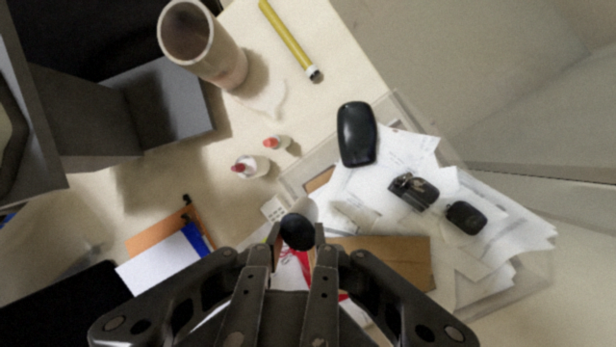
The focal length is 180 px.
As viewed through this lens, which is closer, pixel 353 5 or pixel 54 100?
pixel 54 100

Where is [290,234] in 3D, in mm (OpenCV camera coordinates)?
(-14, 49, 145)

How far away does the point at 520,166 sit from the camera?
0.462 m

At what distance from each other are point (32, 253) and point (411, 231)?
937mm

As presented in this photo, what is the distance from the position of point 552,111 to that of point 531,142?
0.231 metres

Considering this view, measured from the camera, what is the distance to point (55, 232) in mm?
465

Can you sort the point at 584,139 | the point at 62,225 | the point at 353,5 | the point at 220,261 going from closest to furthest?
the point at 220,261, the point at 584,139, the point at 62,225, the point at 353,5

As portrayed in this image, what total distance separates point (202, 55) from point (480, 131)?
1081 millimetres

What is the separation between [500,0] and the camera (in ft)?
2.972

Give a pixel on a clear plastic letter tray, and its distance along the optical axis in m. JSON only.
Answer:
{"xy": [396, 107], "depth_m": 0.298}

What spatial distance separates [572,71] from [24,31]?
1.738 m

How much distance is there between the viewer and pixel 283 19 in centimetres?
34.4

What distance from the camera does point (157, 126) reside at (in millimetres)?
349

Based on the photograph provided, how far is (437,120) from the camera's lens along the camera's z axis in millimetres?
993

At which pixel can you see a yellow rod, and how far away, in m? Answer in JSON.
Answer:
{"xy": [272, 19], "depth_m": 0.327}

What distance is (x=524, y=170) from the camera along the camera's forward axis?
45.9 cm

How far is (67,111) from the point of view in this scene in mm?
268

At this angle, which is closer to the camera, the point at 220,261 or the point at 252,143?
the point at 220,261

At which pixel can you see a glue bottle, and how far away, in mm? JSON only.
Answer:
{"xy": [262, 166], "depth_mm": 330}

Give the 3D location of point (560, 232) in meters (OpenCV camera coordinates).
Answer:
(0.444, 0.104, 0.316)

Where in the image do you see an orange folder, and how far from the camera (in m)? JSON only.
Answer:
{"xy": [163, 229], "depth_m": 0.416}

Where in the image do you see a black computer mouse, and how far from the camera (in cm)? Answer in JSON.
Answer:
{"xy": [358, 118], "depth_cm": 27.4}
